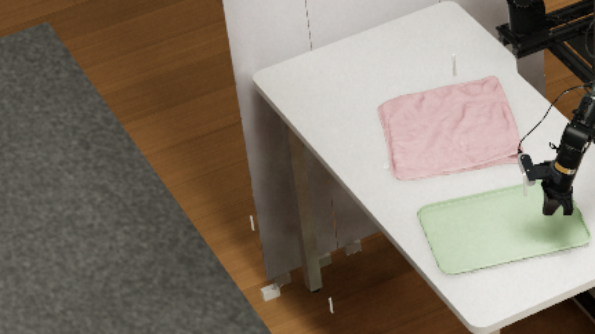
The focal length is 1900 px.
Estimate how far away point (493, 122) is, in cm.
479.4
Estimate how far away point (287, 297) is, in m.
5.508
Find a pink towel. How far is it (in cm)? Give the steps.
Position in the image: (467, 137)
Endpoints: (385, 139), (514, 118)
Apparent size = √((514 - 385)² + (139 - 118)²) = 131 px
Physical size ≈ 33.0 cm
Depth = focal length · physical size / apparent size = 1900 · 33.0 / 131 = 478.6 cm
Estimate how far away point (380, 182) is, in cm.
467.0
